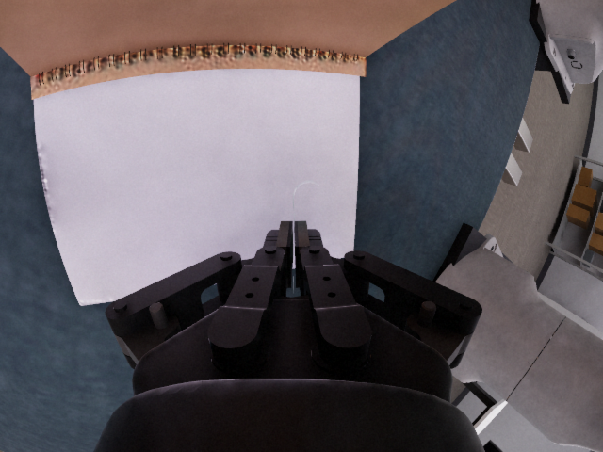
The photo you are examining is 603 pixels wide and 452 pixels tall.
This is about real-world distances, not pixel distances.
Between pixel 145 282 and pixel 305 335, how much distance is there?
0.134m

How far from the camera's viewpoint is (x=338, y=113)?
0.553ft

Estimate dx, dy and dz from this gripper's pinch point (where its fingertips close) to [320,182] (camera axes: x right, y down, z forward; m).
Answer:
(0.017, -0.038, 0.026)

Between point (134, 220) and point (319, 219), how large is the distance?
120mm

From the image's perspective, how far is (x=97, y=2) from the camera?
0.204 ft

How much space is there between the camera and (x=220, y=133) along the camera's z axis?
14.6 cm

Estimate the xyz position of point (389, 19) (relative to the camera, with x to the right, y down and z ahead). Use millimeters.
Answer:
(45, -106, 111)

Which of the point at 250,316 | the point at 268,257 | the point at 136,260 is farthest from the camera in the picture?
the point at 136,260

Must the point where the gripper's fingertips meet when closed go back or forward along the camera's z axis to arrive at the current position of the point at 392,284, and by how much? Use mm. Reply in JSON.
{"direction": "back", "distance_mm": 63}

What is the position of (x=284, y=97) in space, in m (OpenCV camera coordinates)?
(-0.010, -0.076, 0.152)

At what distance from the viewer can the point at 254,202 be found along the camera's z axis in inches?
6.65

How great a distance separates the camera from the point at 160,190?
14.4cm

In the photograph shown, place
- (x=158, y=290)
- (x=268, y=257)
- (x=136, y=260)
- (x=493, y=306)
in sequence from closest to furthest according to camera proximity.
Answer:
(x=158, y=290), (x=268, y=257), (x=136, y=260), (x=493, y=306)

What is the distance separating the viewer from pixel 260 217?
0.570 ft

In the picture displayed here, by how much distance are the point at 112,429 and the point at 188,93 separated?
151 mm

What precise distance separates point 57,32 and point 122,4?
3.6cm

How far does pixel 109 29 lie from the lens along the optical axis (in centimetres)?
8.3

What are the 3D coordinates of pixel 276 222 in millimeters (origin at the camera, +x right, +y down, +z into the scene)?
(-16, -2, 179)

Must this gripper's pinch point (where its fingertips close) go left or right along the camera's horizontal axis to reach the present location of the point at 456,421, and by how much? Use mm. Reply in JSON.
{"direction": "right", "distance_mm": 25}

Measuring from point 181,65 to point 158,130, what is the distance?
38 mm

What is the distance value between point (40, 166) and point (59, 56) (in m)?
0.063

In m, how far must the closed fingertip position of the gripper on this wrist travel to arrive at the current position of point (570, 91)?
0.582

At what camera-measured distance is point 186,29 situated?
0.340 feet

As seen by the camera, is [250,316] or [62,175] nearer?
[250,316]

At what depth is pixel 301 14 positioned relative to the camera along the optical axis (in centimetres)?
10.7

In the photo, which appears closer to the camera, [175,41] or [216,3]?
[216,3]

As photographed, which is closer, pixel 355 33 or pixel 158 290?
pixel 158 290
